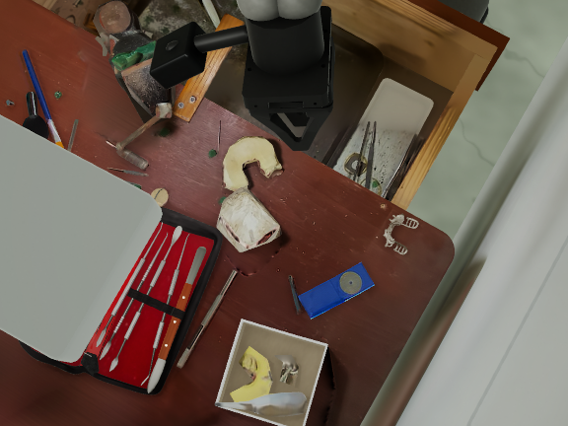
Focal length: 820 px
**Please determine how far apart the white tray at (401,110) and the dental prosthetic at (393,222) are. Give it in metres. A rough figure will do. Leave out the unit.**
0.27

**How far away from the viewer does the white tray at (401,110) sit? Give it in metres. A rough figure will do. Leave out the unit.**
1.16

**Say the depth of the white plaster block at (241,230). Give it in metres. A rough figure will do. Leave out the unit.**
0.92

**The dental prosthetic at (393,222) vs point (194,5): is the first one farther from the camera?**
no

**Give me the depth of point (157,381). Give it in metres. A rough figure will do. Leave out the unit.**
0.91

